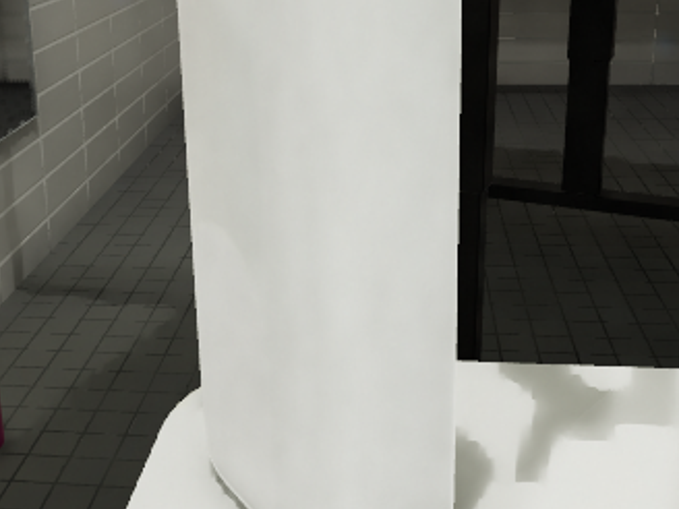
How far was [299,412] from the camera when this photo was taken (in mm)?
225

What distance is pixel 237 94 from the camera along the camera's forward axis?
0.700 feet

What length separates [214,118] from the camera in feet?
0.739

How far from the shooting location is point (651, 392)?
0.324m

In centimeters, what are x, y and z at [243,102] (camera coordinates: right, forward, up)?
(-2.1, 21.2, 3.3)

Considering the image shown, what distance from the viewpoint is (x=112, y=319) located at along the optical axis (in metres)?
1.489

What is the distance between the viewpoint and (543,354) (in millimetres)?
1395

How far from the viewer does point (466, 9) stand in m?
0.921

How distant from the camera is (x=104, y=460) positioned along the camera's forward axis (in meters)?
1.146

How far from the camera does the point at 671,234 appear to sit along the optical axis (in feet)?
5.984
